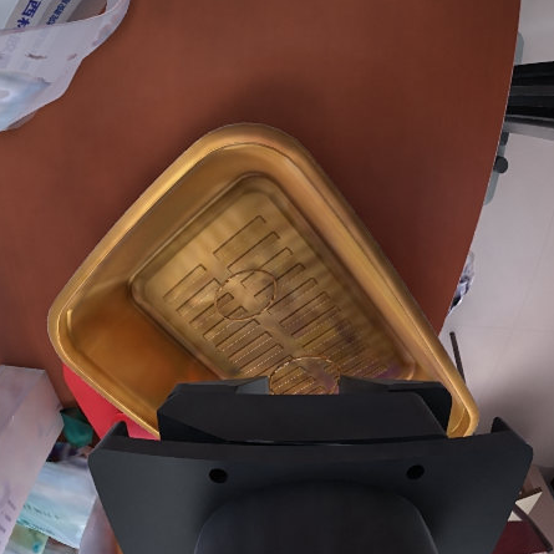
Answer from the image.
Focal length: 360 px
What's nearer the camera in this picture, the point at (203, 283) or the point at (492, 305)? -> the point at (203, 283)
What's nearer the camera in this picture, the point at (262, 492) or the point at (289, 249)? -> the point at (262, 492)
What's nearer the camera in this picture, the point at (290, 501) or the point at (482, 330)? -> the point at (290, 501)
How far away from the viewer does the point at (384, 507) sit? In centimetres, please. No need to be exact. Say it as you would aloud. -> five centimetres
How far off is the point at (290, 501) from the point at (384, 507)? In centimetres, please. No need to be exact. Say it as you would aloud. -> two centimetres
